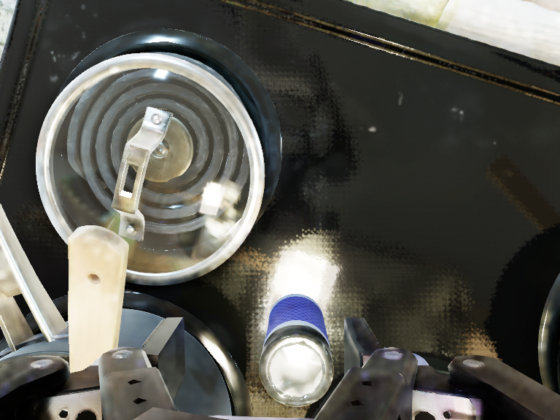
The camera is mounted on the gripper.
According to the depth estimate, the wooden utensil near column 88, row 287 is 22.1 cm from the camera.
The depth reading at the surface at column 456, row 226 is 38.7 cm.
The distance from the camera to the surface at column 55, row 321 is 30.5 cm.
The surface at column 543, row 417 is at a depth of 9.2 cm.
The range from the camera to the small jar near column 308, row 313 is 33.6 cm.
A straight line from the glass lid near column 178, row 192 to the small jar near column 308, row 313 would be 13.0 cm long.
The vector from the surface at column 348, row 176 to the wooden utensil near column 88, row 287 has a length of 22.7 cm.
